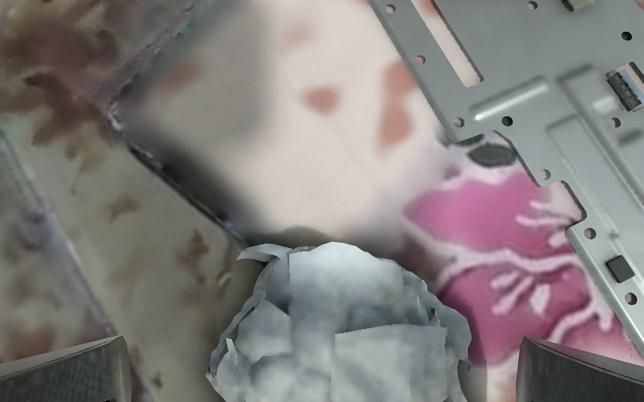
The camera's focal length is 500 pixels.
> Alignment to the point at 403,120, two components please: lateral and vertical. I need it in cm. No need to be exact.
Move 2 cm right and 4 cm up to align with the point at 403,120.
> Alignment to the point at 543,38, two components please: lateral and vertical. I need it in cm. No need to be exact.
Move 6 cm right and 6 cm up to align with the point at 543,38.
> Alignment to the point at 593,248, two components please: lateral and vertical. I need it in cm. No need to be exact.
Move 6 cm right and 1 cm up to align with the point at 593,248.
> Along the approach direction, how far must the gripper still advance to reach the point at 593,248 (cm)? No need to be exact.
3 cm or so.
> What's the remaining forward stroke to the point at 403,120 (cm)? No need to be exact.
Approximately 5 cm.
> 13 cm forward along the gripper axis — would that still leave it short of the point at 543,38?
no
